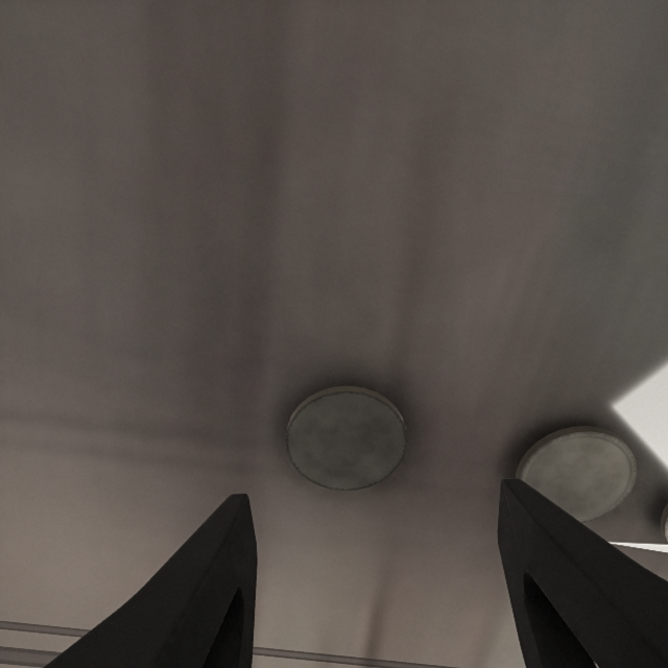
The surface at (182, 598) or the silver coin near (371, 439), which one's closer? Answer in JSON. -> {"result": "surface at (182, 598)"}
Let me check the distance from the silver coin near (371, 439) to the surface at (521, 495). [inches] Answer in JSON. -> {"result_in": 1.6}
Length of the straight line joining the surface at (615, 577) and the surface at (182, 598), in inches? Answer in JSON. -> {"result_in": 1.9}
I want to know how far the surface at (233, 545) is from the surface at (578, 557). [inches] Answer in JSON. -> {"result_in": 1.8}
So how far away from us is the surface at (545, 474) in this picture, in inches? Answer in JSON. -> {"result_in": 5.1}
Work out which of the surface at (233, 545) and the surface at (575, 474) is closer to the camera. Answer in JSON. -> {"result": "surface at (233, 545)"}
